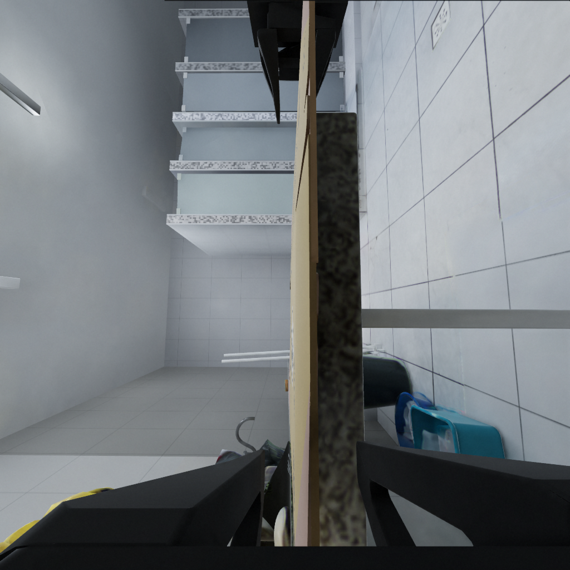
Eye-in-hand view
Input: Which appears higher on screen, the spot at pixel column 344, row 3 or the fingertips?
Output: The spot at pixel column 344, row 3.
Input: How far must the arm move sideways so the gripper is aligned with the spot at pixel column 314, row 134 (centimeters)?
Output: 0.4 centimeters right.
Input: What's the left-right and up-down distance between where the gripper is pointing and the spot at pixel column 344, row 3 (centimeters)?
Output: 5.0 centimeters right / 37.0 centimeters up.
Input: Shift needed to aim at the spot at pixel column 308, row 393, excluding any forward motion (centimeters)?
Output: 0.0 centimeters left / 2.4 centimeters up.
